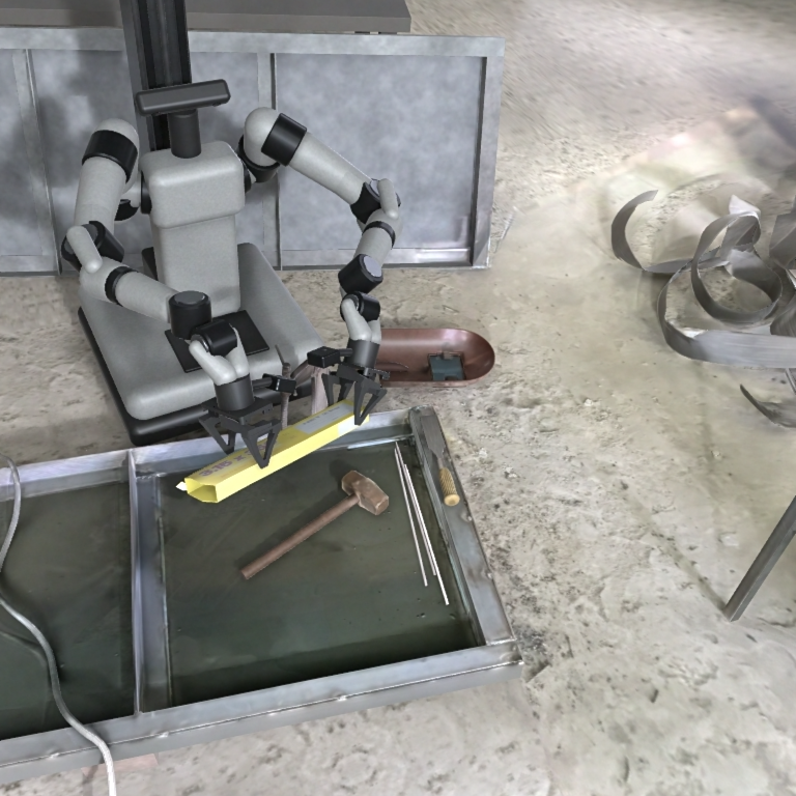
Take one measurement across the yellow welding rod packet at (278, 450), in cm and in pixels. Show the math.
Physical size ≈ 31.5 cm
Endpoints: (190, 495), (353, 413)
Size in pixels = √((353 − 190)² + (495 − 413)²) = 182 px
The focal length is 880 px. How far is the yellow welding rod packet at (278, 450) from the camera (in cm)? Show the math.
Distance = focal length × physical size / size in pixels = 880 × 31.5 / 182 = 152.3 cm
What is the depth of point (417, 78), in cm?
240.9
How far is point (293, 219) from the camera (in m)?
2.523
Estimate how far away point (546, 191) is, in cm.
299.2
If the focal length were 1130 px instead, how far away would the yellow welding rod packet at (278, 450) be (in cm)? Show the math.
Distance = focal length × physical size / size in pixels = 1130 × 31.5 / 182 = 195.6 cm
